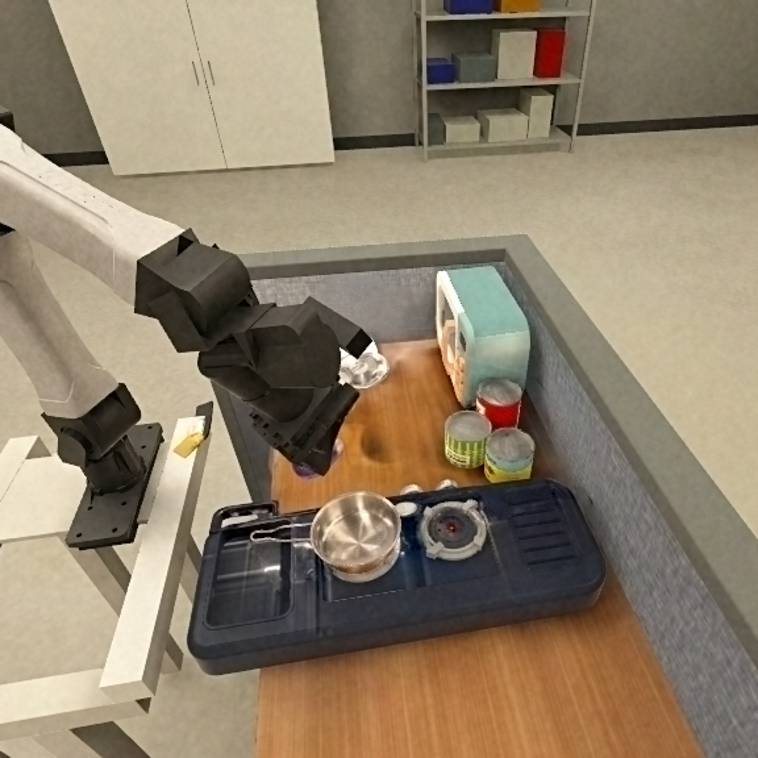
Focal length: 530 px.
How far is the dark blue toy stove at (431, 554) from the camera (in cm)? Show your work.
Actual span ≈ 43.1 cm
Endpoints: (195, 595), (589, 527)
Span in pixels = sqrt((589 - 195)^2 + (595 - 527)^2) = 400 px
Distance = focal length * actual span / span in pixels = 530 * 43.1 / 400 = 57.1 cm
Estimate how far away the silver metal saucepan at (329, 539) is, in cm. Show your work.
Actual span ≈ 7.4 cm
Endpoints: (318, 511), (343, 572)
Span in pixels = sqrt((343 - 318)^2 + (572 - 511)^2) = 66 px
Distance = focal length * actual span / span in pixels = 530 * 7.4 / 66 = 59.4 cm
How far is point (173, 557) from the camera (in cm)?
63.5
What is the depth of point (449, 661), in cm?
53.6
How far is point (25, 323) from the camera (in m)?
0.523
